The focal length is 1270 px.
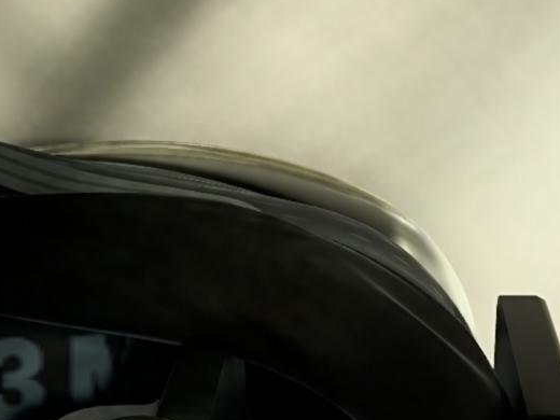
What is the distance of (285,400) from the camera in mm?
214

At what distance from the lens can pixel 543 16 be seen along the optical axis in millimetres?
272

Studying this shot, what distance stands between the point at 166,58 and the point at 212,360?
0.127m

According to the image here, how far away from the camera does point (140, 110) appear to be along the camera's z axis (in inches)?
10.69

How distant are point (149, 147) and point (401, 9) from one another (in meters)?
0.074

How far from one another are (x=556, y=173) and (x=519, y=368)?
13.8cm

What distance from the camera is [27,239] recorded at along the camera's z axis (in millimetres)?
156

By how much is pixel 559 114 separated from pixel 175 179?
4.42 inches

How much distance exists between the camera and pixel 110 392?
21.3 centimetres

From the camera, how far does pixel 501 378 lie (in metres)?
0.166

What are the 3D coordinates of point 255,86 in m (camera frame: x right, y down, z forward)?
(-0.005, -0.026, 0.272)

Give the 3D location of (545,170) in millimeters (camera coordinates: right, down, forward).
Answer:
(59, -9, 279)

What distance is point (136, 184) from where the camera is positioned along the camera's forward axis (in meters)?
0.179

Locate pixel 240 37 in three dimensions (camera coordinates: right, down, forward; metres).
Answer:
(-0.008, -0.036, 0.270)

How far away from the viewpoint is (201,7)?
26.8cm

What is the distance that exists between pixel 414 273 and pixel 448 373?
0.123ft

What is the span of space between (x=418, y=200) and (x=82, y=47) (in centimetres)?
7.9

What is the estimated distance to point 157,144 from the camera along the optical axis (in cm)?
22.6
